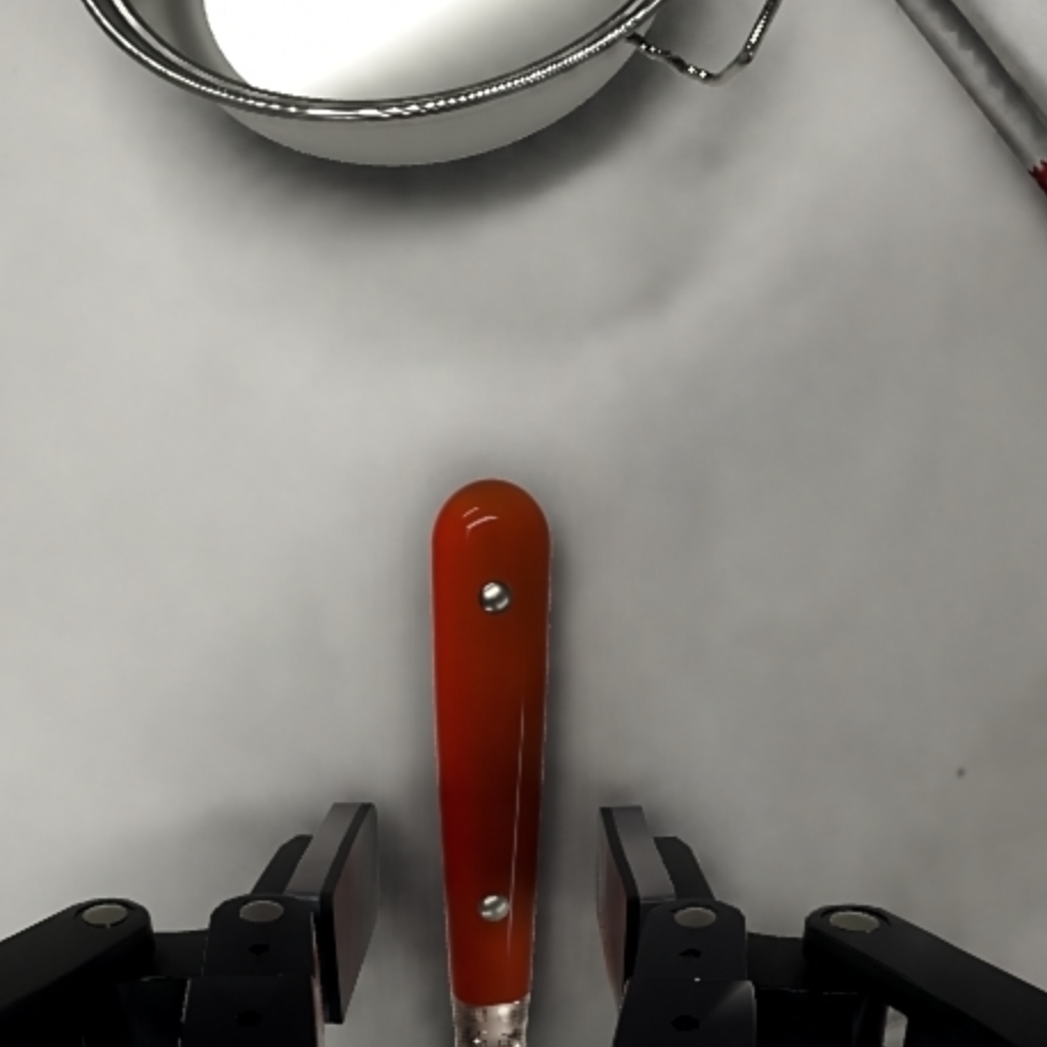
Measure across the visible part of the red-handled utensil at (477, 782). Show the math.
True size: about 1.6 cm
Endpoints: (436, 782), (541, 782)
Size in pixels = 541 - 436 = 105 px
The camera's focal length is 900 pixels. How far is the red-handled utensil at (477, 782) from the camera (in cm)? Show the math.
Distance from the camera = focal length * true size / size in pixels = 900 * 1.6 / 105 = 13.7 cm
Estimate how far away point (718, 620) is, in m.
0.139
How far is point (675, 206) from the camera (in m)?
0.141
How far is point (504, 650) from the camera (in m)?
0.128
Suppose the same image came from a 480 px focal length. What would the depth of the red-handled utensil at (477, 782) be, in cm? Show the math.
Distance from the camera = focal length * true size / size in pixels = 480 * 1.6 / 105 = 7.3 cm
